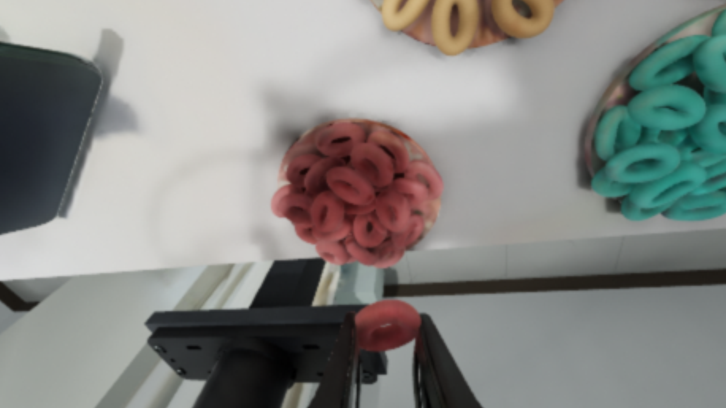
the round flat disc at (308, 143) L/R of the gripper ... left
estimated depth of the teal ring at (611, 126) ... 12.5 centimetres
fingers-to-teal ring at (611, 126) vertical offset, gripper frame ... 6.0 centimetres up
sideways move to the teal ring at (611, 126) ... 10.3 centimetres to the right
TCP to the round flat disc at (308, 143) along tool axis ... 8.1 centimetres
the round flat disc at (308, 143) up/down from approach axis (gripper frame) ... 4.1 centimetres up
